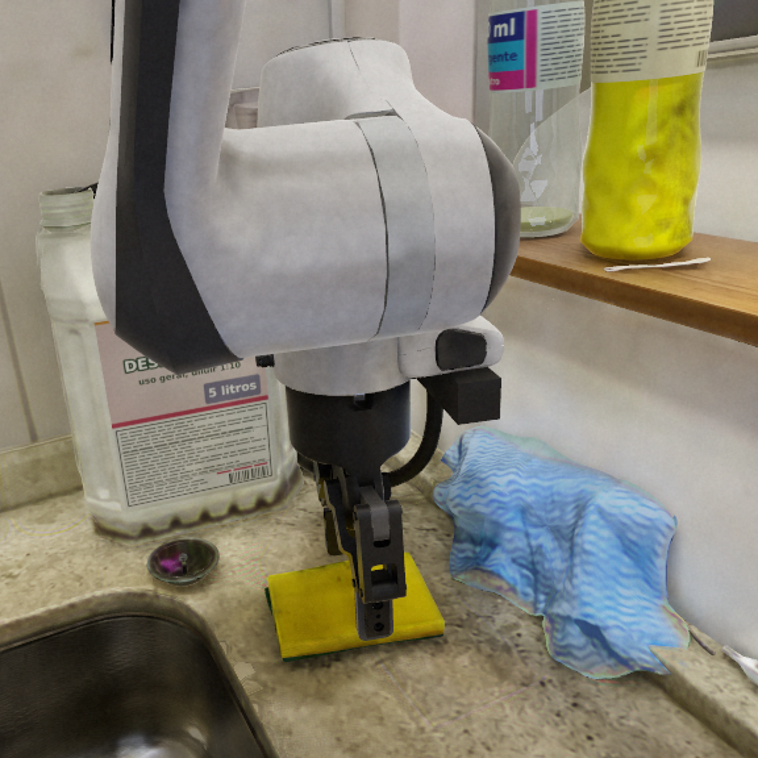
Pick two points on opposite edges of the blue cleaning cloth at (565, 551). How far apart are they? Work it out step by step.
Real size ≈ 10.9 cm
Edges: (534, 615), (605, 473)
Size in the image = sqrt((605 - 534)^2 + (615 - 473)^2) = 159 px
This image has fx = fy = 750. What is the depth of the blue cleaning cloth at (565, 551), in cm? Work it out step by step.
Depth = focal length * real size / size in the image = 750 * 10.9 / 159 = 51.4 cm
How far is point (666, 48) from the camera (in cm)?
40.9
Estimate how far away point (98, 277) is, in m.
0.300
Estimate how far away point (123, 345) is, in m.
0.558
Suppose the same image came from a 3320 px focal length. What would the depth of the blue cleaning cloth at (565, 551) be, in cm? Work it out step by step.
Depth = focal length * real size / size in the image = 3320 * 10.9 / 159 = 227.6 cm
